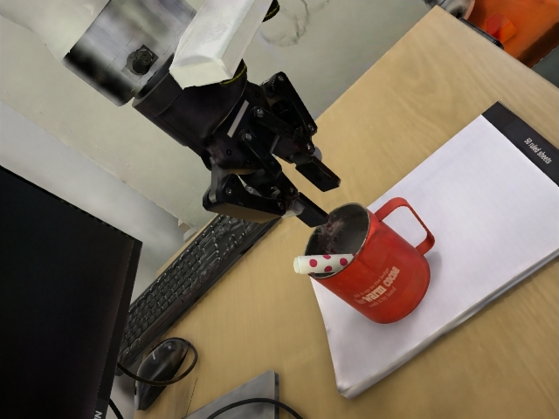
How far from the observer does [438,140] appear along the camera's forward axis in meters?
0.629

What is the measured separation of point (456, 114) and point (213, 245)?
1.469 feet

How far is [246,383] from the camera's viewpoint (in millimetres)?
627

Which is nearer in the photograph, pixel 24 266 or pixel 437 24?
pixel 24 266

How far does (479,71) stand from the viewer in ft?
2.122

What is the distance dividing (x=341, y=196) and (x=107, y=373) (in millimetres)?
374

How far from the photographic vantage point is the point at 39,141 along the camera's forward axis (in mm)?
1213

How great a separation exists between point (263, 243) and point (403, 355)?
0.374 meters

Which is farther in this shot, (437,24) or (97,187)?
(97,187)

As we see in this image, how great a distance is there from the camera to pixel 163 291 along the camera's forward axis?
3.045 ft

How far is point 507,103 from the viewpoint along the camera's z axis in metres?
0.577

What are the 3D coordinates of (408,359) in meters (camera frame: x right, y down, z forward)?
(0.118, 0.137, 0.477)

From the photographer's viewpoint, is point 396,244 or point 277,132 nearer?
point 277,132

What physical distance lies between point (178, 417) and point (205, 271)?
23.6 centimetres

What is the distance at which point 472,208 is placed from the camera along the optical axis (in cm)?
51.6

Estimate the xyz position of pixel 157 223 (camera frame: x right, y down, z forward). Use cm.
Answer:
(-31.6, 3.5, 135.0)

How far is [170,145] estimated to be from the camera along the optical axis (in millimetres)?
1113

